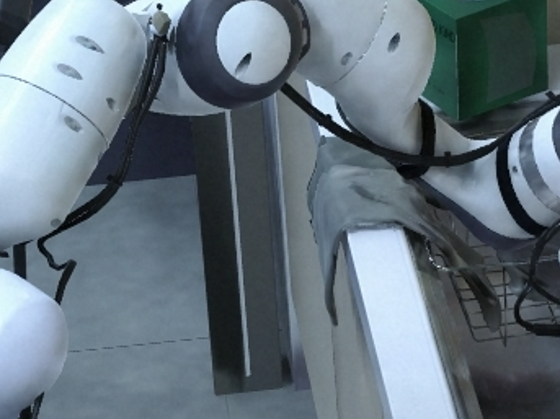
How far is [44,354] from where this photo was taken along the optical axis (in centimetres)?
230.2

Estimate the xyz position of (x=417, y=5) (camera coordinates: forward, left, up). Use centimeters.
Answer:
(256.9, -11.8, 17.5)

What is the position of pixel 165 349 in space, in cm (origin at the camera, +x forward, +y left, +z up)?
(441.4, 16.8, -20.7)

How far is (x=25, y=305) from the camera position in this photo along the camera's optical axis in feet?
7.536

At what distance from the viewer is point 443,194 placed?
272.0 cm

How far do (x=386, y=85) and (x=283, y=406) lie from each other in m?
1.750

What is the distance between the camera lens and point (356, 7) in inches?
99.28

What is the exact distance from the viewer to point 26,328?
2.291 m

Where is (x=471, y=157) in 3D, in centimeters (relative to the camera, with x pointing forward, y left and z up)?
(269.2, -17.2, 4.7)

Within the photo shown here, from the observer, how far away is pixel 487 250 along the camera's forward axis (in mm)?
3218

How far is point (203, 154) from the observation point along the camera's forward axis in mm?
4103

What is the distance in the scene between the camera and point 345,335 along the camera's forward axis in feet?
10.738

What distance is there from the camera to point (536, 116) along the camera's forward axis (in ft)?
8.881
